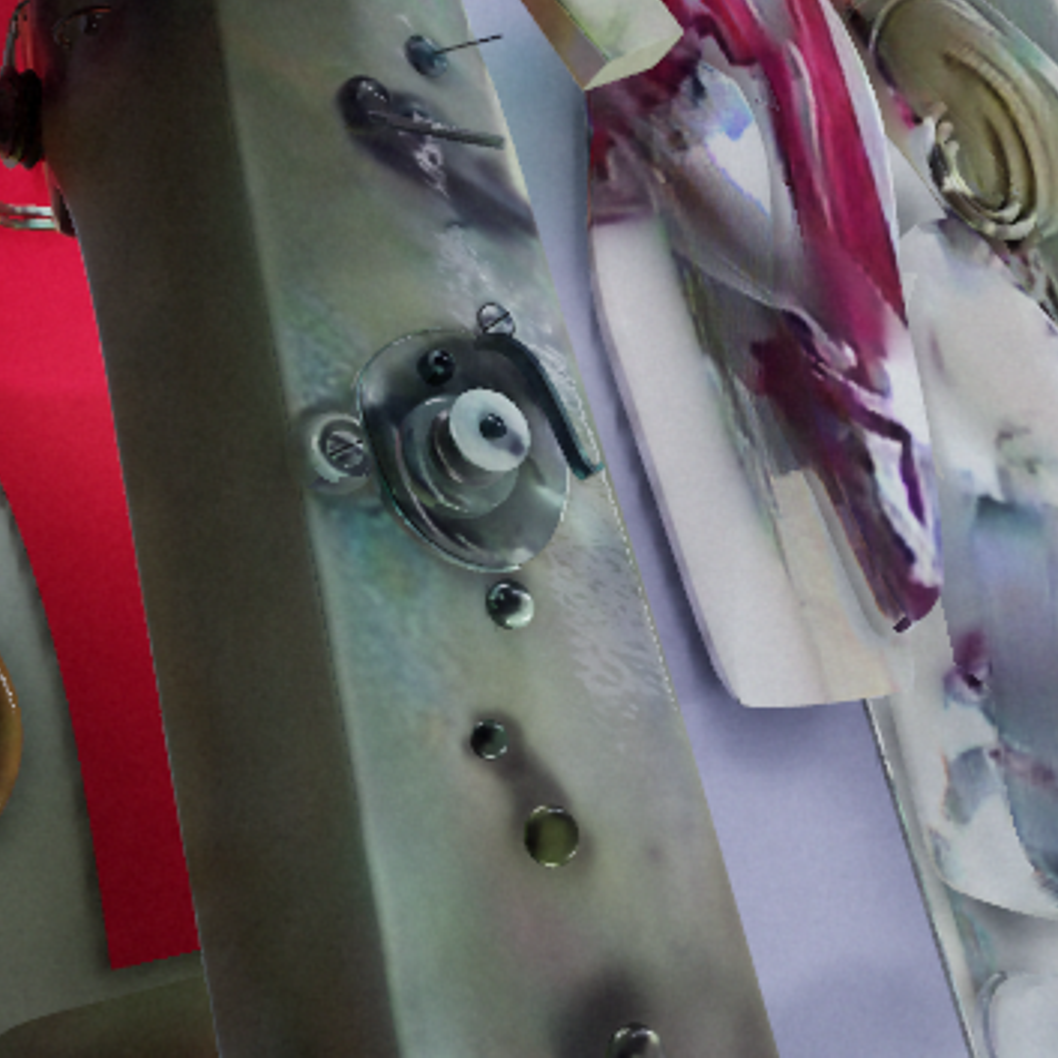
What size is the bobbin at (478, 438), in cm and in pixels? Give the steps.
True size ≈ 2.4 cm
Edge pixels: (439, 473), (516, 407)
Size in the image = √((516 − 439)² + (473 − 407)²) = 101 px
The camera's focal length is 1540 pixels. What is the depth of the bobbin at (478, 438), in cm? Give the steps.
Distance from the camera = focal length × true size / size in the image = 1540 × 2.4 / 101 = 36.6 cm
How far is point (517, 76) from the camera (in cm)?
77.6
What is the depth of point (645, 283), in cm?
74.3
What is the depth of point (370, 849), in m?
0.328
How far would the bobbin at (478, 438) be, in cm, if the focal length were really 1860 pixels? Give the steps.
Distance from the camera = focal length × true size / size in the image = 1860 × 2.4 / 101 = 44.2 cm
